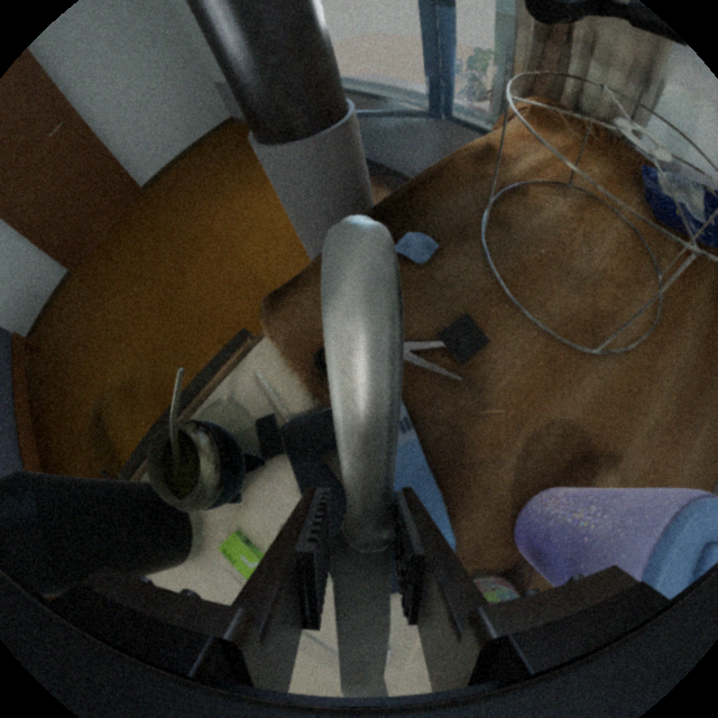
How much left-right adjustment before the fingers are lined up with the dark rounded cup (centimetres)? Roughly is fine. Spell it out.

left thirteen centimetres

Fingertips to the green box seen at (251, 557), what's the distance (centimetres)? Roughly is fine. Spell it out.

twenty-nine centimetres

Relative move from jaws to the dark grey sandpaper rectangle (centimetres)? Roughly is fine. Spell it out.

right twelve centimetres, up nine centimetres, forward twenty-six centimetres

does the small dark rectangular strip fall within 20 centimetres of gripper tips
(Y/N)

N

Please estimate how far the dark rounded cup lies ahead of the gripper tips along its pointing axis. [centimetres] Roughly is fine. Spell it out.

fifteen centimetres

